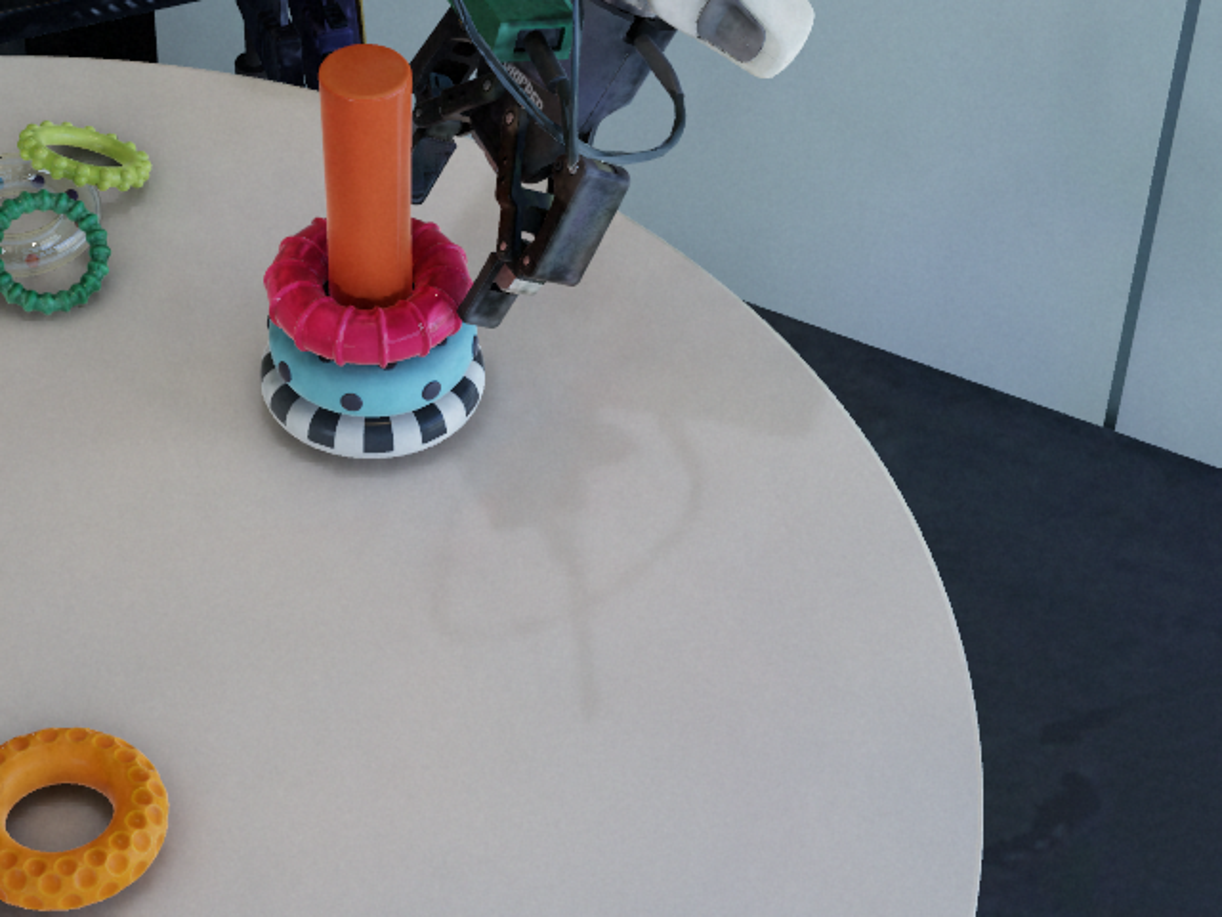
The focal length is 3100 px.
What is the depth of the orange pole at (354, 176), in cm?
137.0
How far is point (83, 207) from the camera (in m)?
1.522
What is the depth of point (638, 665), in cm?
136.3
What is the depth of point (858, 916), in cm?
127.1
